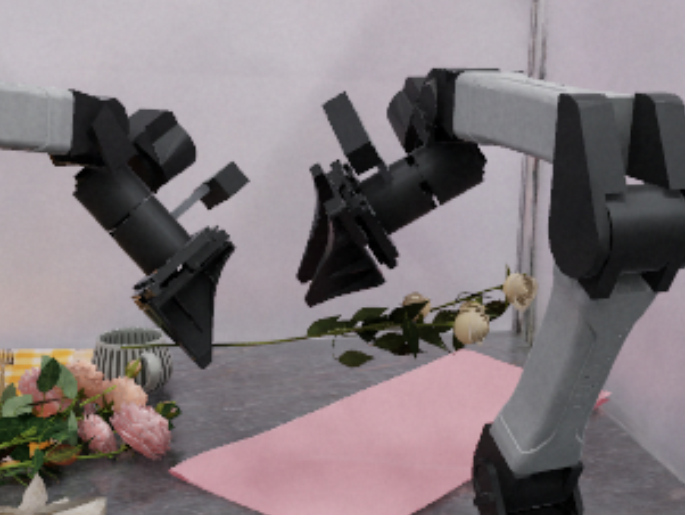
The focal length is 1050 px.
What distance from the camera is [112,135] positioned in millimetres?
962

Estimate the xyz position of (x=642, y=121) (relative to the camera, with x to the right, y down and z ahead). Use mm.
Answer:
(212, -95, 735)

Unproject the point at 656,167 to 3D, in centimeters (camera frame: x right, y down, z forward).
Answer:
(21.9, -6.3, 72.3)

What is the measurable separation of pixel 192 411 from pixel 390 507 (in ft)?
1.266

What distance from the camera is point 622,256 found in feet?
2.293

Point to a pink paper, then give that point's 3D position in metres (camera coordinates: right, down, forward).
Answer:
[385,429], at (0.054, 0.212, 1.284)

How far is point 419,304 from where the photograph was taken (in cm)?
108.6

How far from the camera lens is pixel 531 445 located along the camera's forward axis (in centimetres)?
82.5

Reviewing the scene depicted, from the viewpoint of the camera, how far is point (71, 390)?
1214 millimetres

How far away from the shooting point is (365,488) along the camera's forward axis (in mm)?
1123

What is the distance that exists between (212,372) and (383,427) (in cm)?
33.4

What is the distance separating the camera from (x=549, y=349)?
0.792 metres

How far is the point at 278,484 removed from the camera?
1.131m
